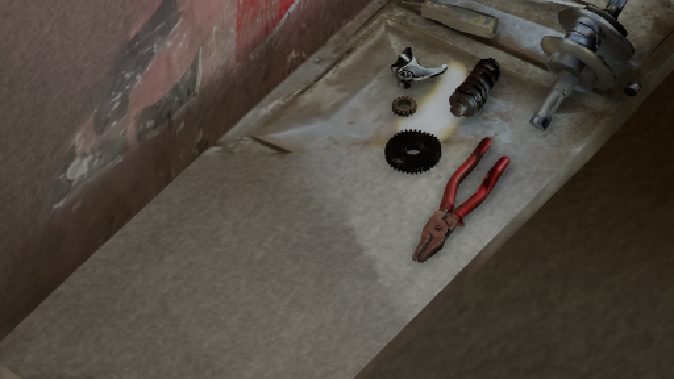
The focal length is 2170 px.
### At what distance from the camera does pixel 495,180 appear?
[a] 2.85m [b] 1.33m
[a]

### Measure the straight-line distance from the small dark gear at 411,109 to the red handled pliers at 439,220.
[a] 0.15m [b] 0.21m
[b]

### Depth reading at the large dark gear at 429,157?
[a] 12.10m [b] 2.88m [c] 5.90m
[b]

